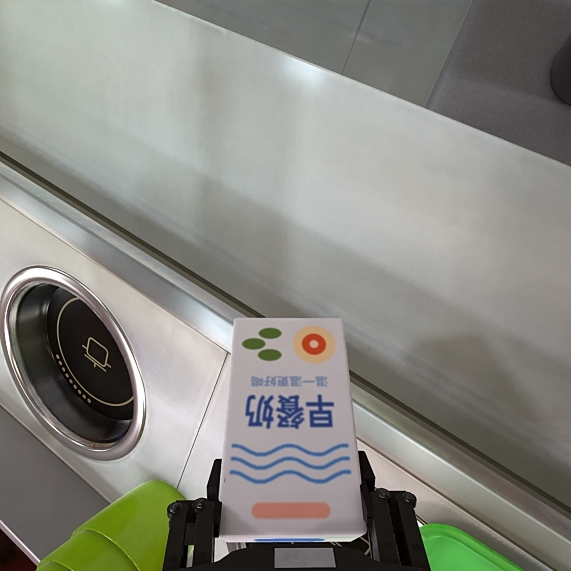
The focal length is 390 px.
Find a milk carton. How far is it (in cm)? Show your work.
Pixel: (303, 483)
Endpoints: (291, 318), (293, 541)
Size in pixels = √((293 − 291)² + (541 − 318)²) = 223 px
Physical size ≈ 10.4 cm
Distance from the camera = focal length × physical size ÷ size in pixels = 390 × 10.4 ÷ 223 = 18.2 cm
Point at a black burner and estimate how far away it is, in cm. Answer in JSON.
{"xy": [33, 375], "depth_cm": 49.7}
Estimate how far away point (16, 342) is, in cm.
48.4
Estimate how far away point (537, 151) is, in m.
0.72
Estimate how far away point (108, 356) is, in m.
0.47
